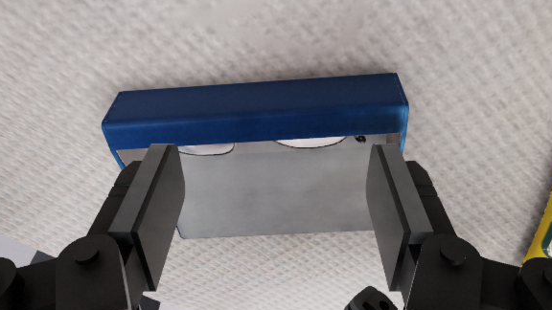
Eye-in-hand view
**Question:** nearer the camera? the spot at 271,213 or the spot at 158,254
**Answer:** The spot at 158,254

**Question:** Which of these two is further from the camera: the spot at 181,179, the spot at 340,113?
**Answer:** The spot at 340,113

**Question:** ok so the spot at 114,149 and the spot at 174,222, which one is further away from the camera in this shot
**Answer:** The spot at 114,149

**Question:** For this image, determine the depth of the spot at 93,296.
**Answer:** 3.0 inches

